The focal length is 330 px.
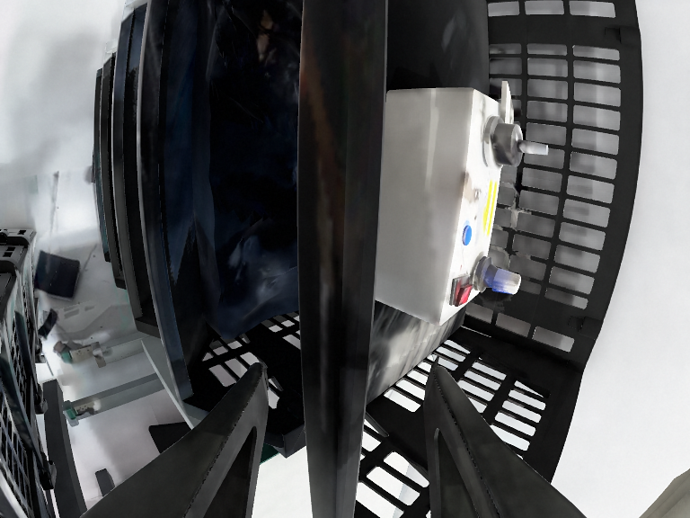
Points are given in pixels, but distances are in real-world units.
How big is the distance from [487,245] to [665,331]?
292 mm

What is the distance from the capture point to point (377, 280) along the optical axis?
20.8cm

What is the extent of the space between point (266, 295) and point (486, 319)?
294 millimetres

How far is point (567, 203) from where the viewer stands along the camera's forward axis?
0.315 meters

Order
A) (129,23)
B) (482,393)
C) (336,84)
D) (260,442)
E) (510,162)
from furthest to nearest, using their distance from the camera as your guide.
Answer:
(482,393) → (129,23) → (510,162) → (260,442) → (336,84)

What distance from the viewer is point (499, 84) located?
33.6cm

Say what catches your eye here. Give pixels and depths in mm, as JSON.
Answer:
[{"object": "black crate", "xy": [339, 270], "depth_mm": 73}, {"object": "white box", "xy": [426, 190], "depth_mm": 176}]

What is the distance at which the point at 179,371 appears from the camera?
24.9cm

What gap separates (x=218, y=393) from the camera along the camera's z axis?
0.272 meters

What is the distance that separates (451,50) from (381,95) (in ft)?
0.756

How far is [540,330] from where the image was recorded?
0.366 meters

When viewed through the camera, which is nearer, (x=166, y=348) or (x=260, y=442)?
(x=260, y=442)

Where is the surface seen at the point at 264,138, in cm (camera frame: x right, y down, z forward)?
(-7.7, -11.6, 29.3)

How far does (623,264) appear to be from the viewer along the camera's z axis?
27.8 cm

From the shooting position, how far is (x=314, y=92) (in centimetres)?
6.6

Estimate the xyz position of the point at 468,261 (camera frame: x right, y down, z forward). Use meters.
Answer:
(0.075, 0.001, 0.188)

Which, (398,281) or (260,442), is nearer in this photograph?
(260,442)

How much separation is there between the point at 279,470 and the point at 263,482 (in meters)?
0.021
